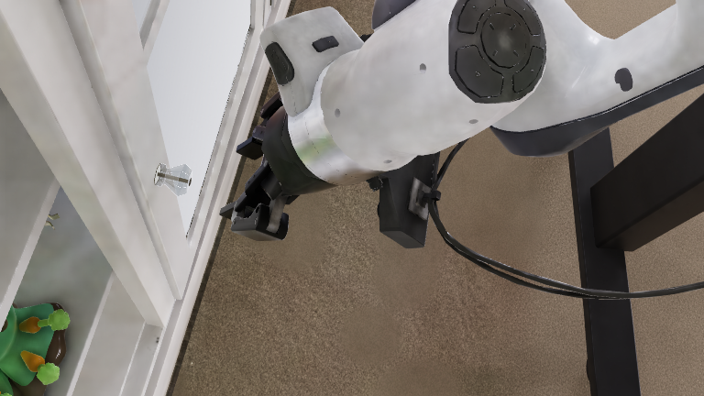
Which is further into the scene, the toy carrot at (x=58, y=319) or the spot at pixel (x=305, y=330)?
The spot at pixel (x=305, y=330)

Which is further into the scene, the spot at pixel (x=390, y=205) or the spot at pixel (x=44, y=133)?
The spot at pixel (x=390, y=205)

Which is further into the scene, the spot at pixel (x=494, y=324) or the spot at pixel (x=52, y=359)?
The spot at pixel (x=494, y=324)

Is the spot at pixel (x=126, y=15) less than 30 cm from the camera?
No

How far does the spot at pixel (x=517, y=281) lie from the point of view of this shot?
57.2 cm

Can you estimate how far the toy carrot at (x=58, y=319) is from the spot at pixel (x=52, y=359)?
6.2 cm

